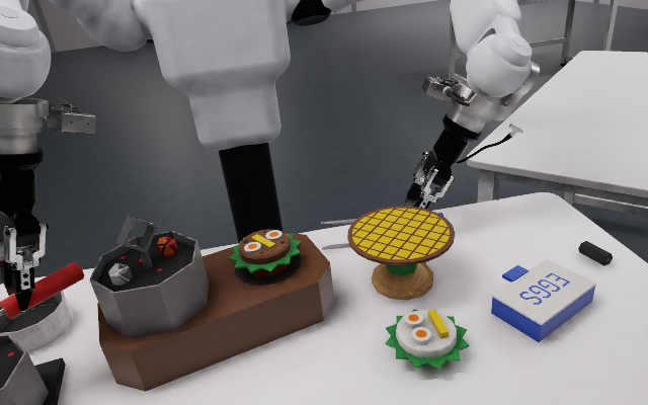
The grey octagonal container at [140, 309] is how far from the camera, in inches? 23.4in
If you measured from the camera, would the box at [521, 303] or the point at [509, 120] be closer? the box at [521, 303]
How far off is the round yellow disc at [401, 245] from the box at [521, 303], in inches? 7.0in
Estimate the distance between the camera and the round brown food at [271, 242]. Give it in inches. 27.5in
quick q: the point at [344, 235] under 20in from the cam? no
